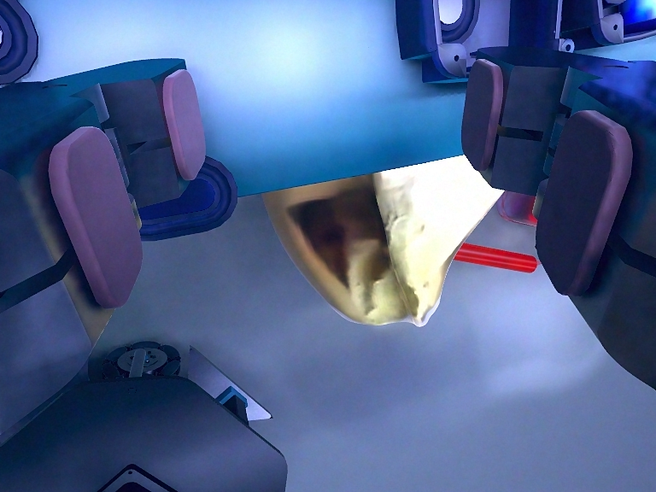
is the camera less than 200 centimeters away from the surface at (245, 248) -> yes
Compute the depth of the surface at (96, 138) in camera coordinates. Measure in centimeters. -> about 7.0 centimeters
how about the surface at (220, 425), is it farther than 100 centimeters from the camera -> no
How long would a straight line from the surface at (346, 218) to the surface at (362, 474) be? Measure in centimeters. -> about 98.3 centimeters
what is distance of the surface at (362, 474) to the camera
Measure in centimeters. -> about 125.8 centimeters
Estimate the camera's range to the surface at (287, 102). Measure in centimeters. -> about 16.6 centimeters
